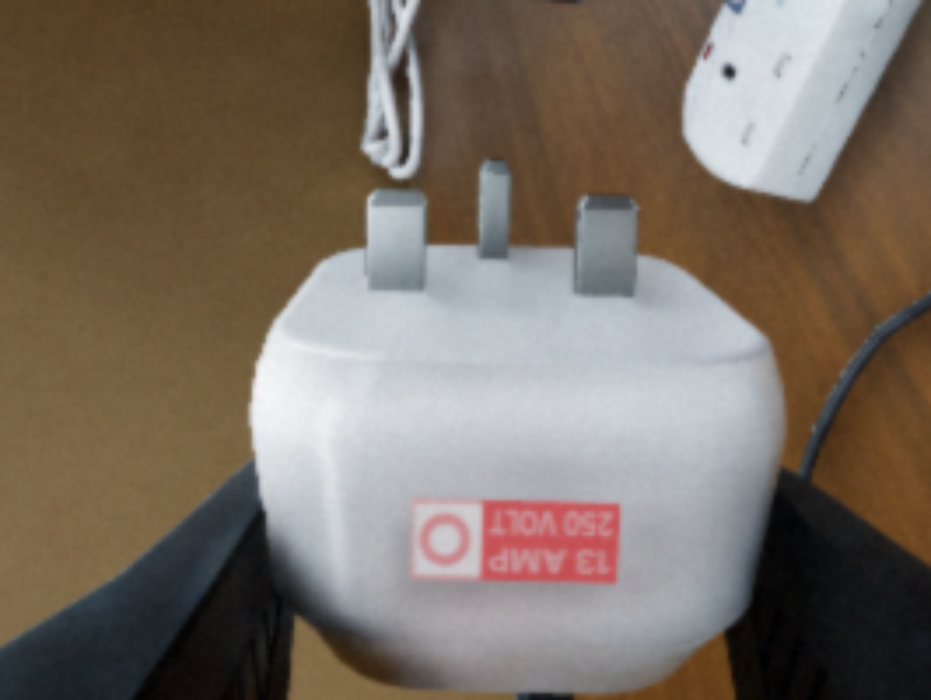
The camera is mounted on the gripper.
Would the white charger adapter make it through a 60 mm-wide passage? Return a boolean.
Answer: true
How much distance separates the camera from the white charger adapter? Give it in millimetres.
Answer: 82 mm
